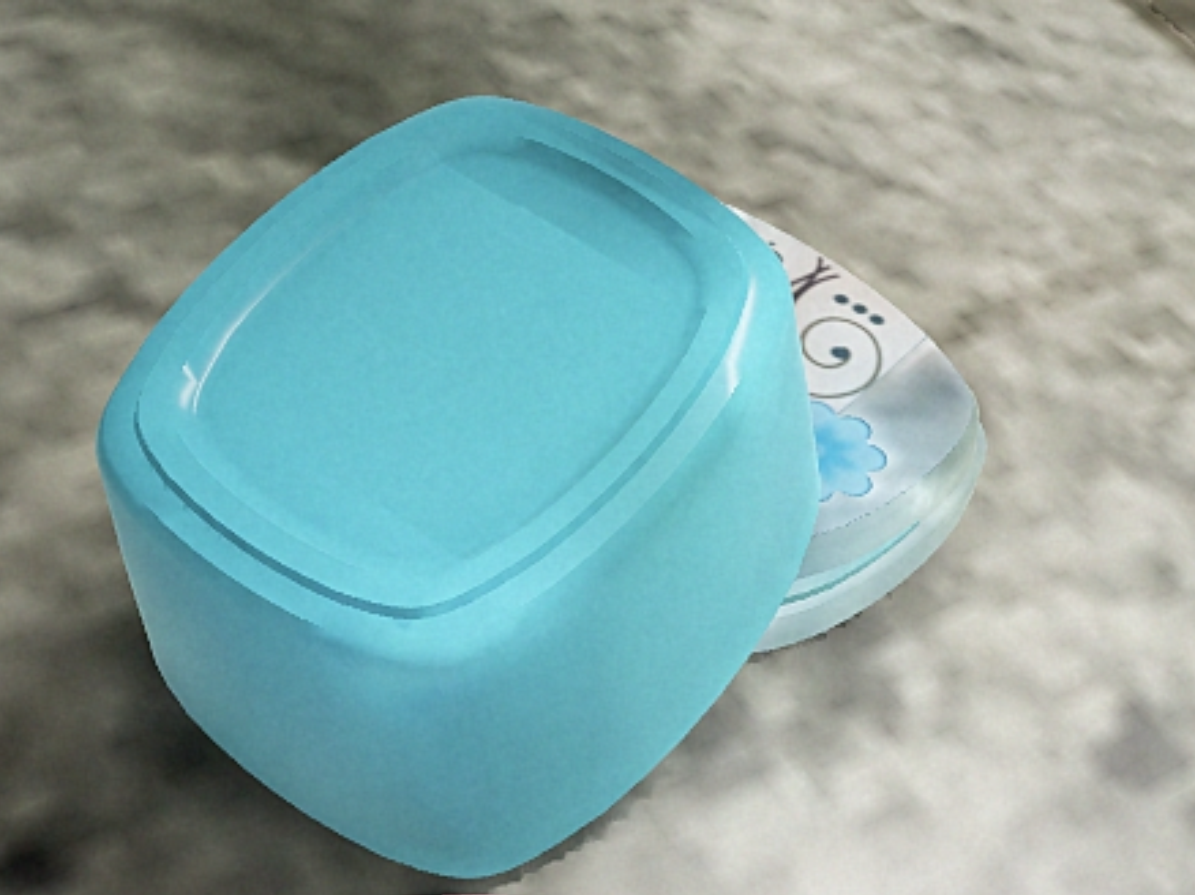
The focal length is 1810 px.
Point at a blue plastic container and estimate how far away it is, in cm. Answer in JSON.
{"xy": [366, 410], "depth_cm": 31.4}
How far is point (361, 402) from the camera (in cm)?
31.5
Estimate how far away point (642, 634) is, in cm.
32.7
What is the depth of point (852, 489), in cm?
40.4
